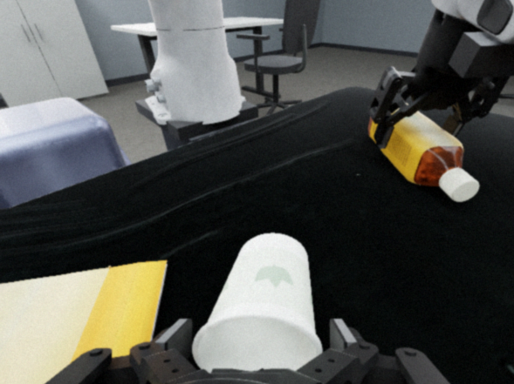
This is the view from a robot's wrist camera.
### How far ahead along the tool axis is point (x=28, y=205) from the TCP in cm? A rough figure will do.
14 centimeters

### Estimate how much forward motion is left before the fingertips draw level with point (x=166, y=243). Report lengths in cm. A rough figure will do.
9 centimeters

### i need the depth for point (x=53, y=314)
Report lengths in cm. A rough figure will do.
20 centimeters

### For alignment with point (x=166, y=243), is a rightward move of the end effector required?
No

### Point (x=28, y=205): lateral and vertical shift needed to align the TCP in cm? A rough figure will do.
Left 28 centimeters and up 9 centimeters

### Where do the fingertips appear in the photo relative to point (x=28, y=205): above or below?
Below

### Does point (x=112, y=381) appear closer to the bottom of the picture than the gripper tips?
Yes

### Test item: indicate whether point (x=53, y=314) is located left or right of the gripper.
Left

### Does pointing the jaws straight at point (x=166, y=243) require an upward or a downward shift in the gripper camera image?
Up

